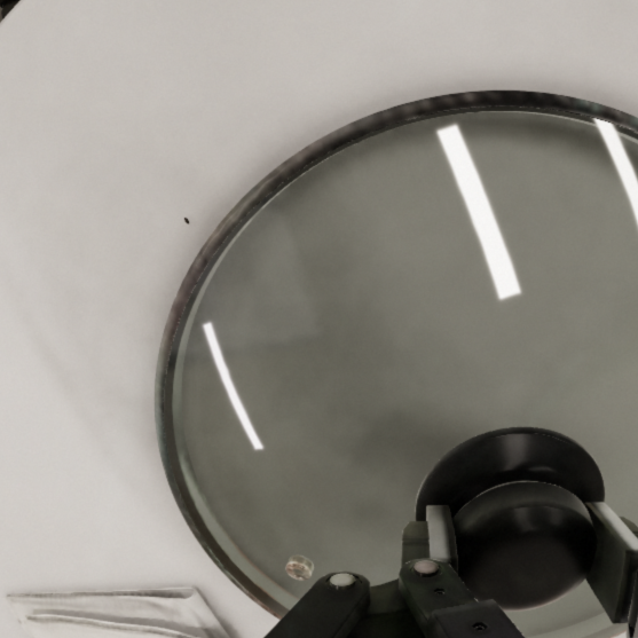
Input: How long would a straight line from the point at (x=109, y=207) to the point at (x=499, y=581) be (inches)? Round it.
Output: 7 in
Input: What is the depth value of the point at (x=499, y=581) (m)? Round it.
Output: 0.13 m
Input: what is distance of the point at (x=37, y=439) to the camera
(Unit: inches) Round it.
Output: 9 in
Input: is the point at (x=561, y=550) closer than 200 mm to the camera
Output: yes
